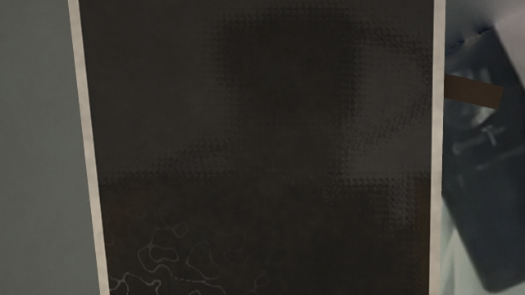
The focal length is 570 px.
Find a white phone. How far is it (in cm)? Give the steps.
Position in the image: (252, 265)
Opposite edges: (88, 185), (441, 177)
Size in pixels = √((441 − 88)² + (185 − 177)²) = 353 px
True size ≈ 7.3 cm
Depth = focal length × true size ÷ size in pixels = 570 × 7.3 ÷ 353 = 11.8 cm
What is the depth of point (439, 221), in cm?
11.9
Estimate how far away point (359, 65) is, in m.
0.112
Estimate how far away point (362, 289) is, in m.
0.122
